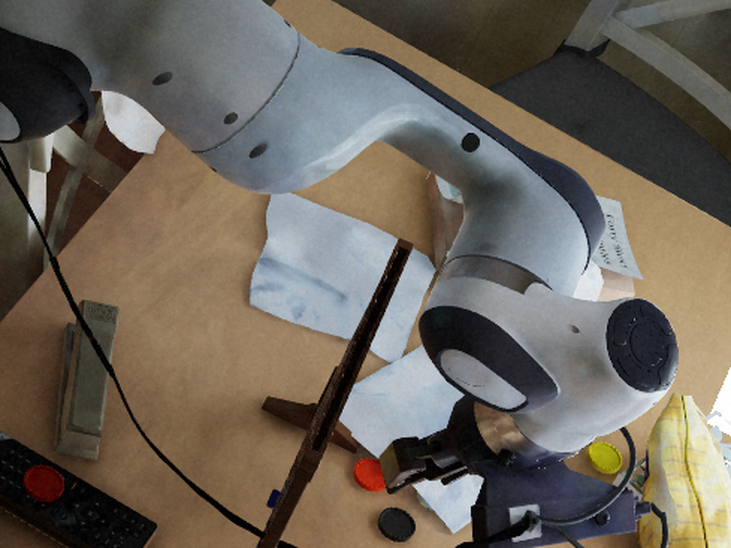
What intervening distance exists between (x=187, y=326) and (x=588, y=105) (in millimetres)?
977

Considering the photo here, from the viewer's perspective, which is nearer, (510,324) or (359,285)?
(510,324)

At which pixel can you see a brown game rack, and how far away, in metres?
(304, 472), 1.719 metres

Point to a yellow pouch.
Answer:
(701, 490)

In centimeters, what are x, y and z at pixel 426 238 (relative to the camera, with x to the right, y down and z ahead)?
(5.9, -3.4, 228.3)

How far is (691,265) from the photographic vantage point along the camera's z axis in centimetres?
238.8

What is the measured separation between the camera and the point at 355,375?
178.1 cm

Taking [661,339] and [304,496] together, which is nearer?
[661,339]

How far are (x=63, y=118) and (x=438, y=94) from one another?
0.277 meters

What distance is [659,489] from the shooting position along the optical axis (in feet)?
6.738

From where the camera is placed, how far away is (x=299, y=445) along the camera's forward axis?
6.724ft

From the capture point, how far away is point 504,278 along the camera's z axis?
66.78 inches

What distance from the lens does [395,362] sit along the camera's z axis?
7.046 feet

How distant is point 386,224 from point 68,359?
397mm

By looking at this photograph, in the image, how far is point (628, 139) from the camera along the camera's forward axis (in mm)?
2918

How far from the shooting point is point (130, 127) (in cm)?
216.2

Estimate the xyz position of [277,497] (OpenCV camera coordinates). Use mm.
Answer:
(-72, 183, 1939)

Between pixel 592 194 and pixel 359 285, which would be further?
pixel 359 285

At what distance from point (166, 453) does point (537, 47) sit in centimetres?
137.9

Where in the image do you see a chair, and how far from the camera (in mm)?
(592,106), 2940 mm
